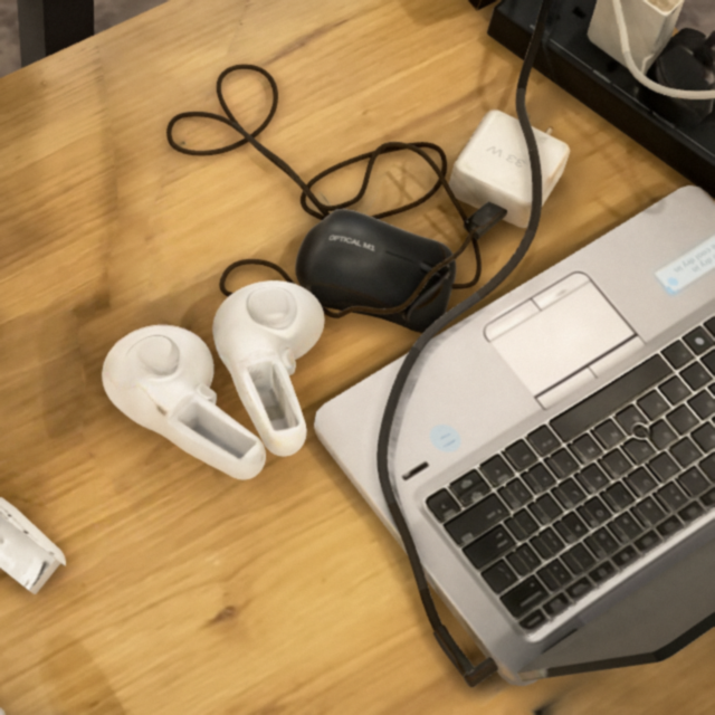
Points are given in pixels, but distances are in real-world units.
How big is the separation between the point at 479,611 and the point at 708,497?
6.44 inches

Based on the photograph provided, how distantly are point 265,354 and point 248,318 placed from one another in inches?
1.01

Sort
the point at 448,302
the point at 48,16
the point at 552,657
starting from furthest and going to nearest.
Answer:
the point at 48,16, the point at 448,302, the point at 552,657

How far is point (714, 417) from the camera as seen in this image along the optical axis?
4.214 ft

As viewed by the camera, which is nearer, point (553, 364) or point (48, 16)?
point (553, 364)

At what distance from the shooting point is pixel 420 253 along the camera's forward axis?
1309 millimetres

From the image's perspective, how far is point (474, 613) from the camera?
120.3 cm

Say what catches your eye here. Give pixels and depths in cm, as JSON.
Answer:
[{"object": "white battery pack", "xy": [28, 564], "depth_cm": 118.7}, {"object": "black usb plug", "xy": [485, 217], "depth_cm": 133.6}, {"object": "white cables", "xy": [615, 3], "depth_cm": 132.6}, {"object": "black laptop power plug", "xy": [456, 651], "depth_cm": 118.8}, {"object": "black laptop power cord", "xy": [431, 616], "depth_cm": 119.7}, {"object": "black mouse cord", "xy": [321, 207], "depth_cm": 133.6}]

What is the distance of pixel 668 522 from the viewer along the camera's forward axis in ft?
4.08

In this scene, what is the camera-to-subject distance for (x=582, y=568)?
1.22 meters

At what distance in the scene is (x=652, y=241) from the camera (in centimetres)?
134.7

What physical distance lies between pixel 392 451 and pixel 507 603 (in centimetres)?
11.8

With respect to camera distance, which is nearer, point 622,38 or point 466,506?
point 466,506

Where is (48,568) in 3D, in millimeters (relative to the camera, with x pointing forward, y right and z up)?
(1186, -177, -121)

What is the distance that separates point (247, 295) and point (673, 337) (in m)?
0.27

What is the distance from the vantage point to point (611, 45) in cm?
138.5

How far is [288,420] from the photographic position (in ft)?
4.06

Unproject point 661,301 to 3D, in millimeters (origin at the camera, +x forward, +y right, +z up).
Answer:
(1325, 195, 36)
